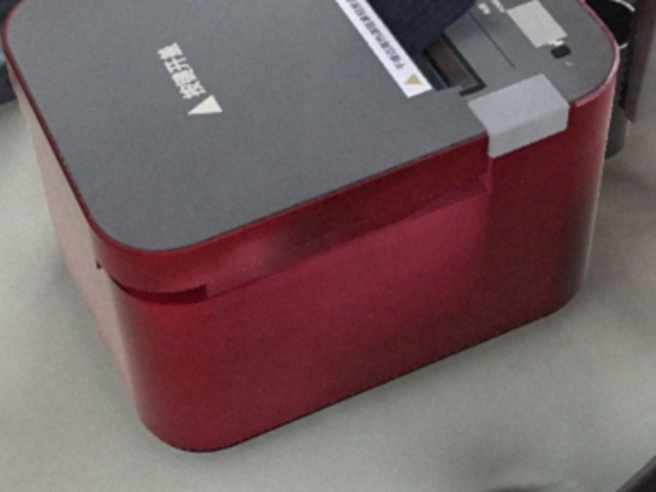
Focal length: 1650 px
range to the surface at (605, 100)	0.47 metres
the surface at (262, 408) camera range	0.50 metres
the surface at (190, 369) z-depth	0.47 metres
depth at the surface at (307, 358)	0.49 metres
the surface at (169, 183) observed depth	0.45 metres
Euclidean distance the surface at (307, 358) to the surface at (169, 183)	0.08 metres
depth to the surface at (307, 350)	0.49 metres
